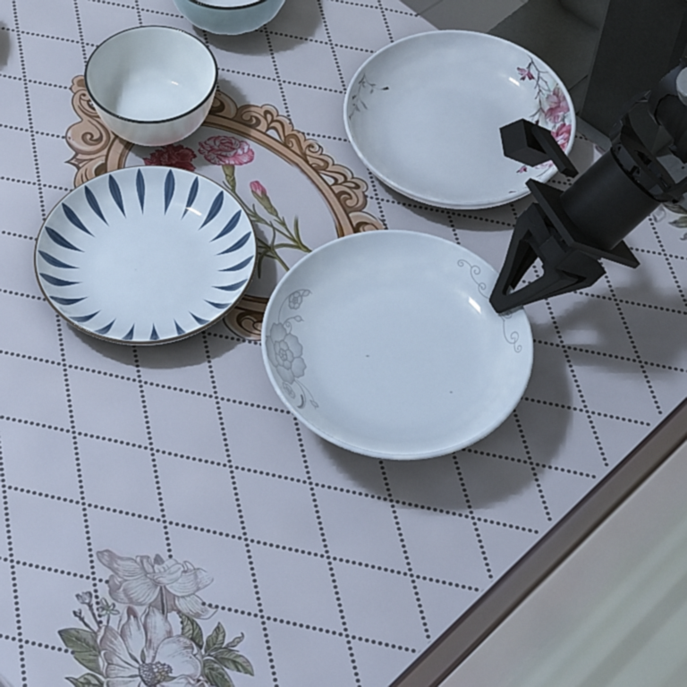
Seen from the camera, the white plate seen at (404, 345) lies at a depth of 115 centimetres.
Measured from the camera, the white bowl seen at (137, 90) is 132 centimetres away.
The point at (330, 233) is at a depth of 126 centimetres.
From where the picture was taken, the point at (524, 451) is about 114 centimetres away.
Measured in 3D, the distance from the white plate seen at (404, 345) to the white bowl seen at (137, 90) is 38 centimetres.
